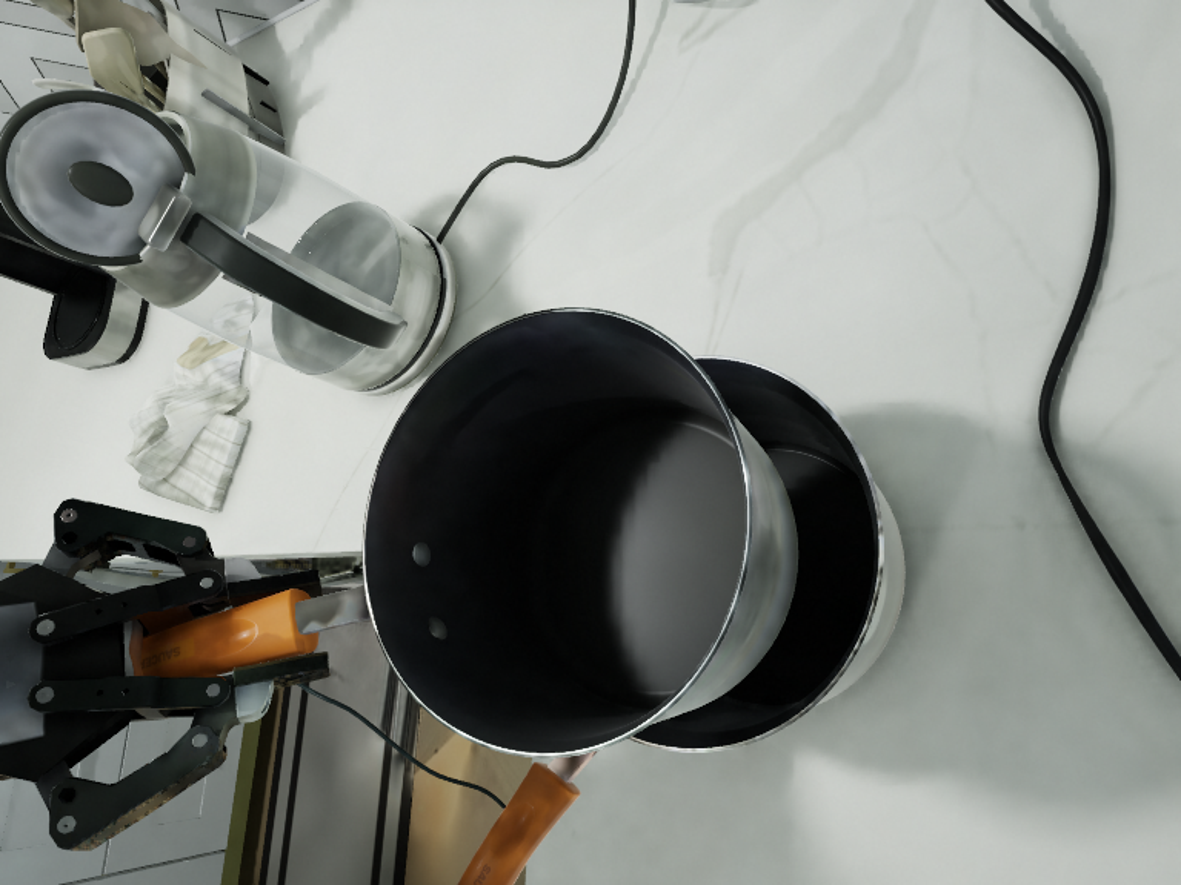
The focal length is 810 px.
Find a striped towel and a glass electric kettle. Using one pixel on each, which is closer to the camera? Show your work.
Striped towel: pixel (208, 454), depth: about 81.3 cm
Glass electric kettle: pixel (257, 266), depth: about 51.0 cm
Compare the depths: 51.0 < 81.3
Closer to the camera: glass electric kettle
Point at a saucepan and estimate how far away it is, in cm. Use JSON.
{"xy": [603, 555], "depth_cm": 40.7}
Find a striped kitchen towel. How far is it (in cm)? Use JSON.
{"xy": [199, 392], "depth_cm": 83.2}
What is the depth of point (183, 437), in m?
0.824
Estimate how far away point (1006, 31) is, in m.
0.503
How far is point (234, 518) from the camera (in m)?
0.794
